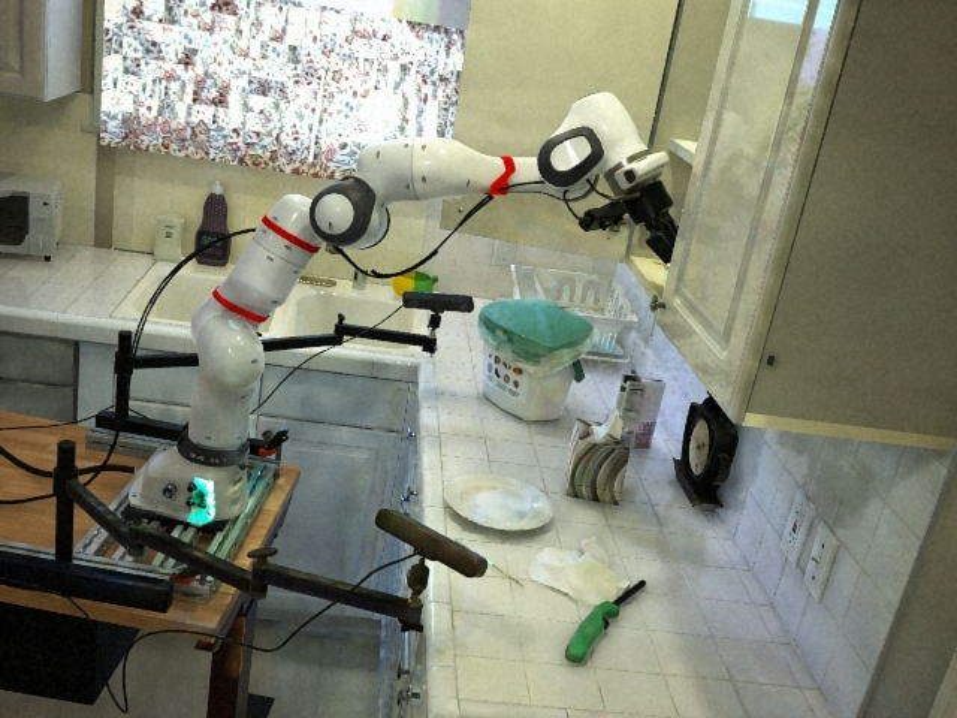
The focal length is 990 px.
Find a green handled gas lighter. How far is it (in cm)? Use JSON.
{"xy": [582, 636], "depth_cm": 155.3}
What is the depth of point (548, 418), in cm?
237.2
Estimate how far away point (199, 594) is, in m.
1.71
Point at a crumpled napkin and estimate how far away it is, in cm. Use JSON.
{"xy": [552, 566], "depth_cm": 173.7}
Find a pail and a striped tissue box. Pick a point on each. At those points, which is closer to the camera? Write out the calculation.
Pail: pixel (543, 361), depth ≈ 225.7 cm
Striped tissue box: pixel (591, 462), depth ≈ 200.4 cm
Depths: 200.4 < 225.7
Closer to the camera: striped tissue box
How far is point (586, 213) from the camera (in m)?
1.66
